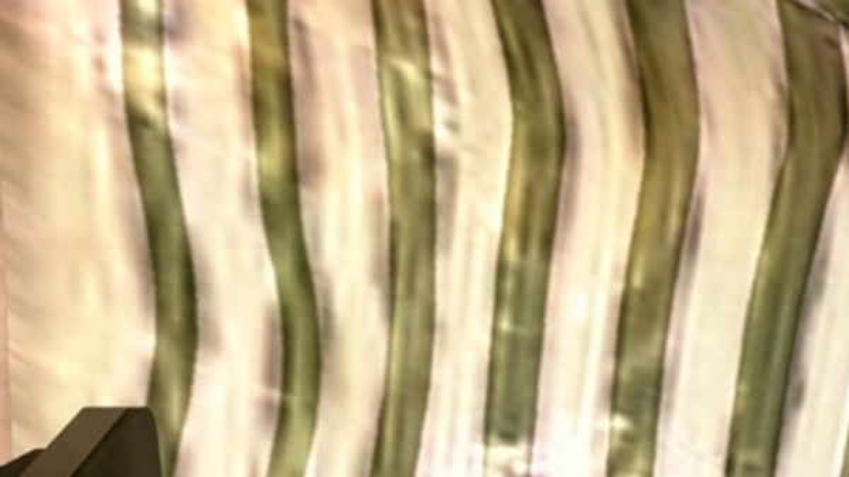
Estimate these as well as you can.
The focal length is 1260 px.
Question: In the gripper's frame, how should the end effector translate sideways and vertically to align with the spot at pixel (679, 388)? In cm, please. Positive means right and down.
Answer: (+2.9, +2.5)

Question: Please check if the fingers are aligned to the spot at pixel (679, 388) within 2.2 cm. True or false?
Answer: False.

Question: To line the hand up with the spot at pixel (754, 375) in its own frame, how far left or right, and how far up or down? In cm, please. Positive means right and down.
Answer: (+4.4, +2.3)

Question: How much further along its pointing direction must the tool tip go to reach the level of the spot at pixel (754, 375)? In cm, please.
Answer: 9.2

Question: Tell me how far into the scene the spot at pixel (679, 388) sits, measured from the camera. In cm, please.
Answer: 24.8

